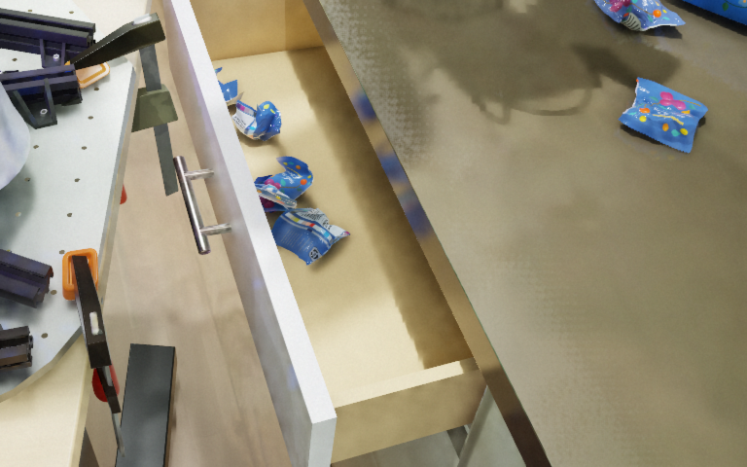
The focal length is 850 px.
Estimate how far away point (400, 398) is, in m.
0.683
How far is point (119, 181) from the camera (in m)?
0.756
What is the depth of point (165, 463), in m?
1.437
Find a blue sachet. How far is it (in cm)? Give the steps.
Location: (312, 243)
Endpoints: (281, 214), (327, 250)
Apparent size = sqrt((327 - 281)^2 + (250 - 214)^2) = 58 px
Real size: about 6.0 cm
Distance from the camera = focal length * real size / apparent size = 850 * 6.0 / 58 = 87.9 cm
